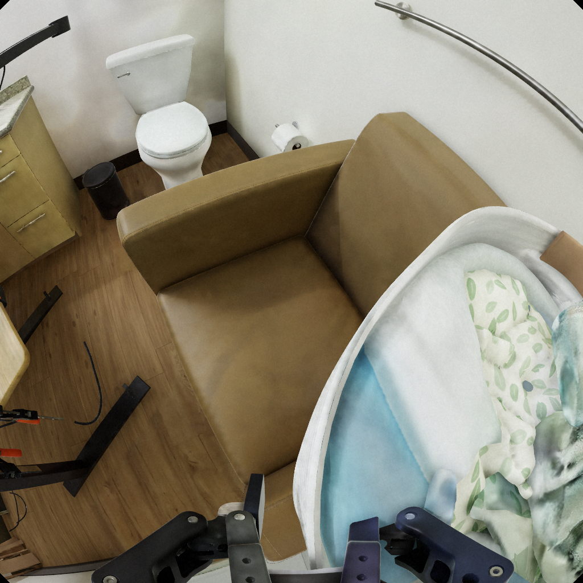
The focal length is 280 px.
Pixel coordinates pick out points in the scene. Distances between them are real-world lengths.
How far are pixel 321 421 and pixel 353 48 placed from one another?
36.46 inches

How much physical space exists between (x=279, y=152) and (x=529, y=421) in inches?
56.13

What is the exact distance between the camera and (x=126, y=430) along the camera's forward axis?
0.930 meters

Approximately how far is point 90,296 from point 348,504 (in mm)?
1499

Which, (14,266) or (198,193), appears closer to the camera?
(198,193)

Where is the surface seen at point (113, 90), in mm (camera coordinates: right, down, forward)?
(-1021, -1154, 1077)

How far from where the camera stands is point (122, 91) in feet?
3.295

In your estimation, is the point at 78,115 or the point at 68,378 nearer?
the point at 68,378

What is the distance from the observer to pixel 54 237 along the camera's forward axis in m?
1.105

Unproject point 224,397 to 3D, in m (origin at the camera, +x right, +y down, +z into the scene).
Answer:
(-0.158, 0.249, 0.611)

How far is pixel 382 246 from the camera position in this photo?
0.627 m

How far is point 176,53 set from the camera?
981 millimetres

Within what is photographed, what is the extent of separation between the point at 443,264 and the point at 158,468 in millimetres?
1207

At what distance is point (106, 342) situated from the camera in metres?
1.081

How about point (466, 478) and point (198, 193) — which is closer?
point (466, 478)

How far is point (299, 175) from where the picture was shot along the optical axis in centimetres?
64.1

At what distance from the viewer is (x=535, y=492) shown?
0.108 metres
